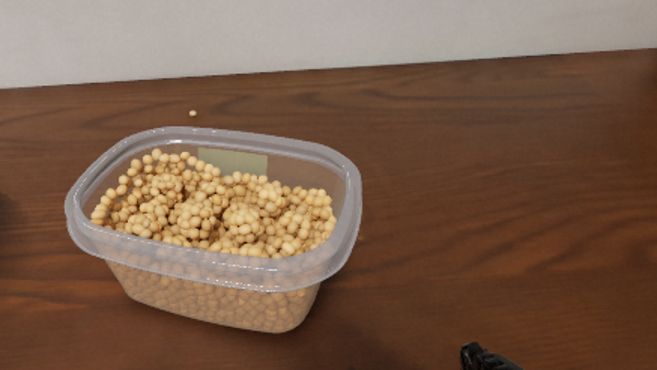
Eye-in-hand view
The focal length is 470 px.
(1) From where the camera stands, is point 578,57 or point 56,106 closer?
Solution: Point 56,106
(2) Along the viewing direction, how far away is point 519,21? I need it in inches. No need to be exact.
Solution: Roughly 25in
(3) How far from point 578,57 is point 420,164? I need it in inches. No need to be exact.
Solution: Roughly 13in
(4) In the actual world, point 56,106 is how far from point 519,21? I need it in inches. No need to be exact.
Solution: Roughly 22in
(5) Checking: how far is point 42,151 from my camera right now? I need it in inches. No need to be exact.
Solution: Roughly 16in
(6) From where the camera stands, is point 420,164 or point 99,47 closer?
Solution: Point 420,164
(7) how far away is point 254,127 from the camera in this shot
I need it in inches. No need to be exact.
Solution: Roughly 18in
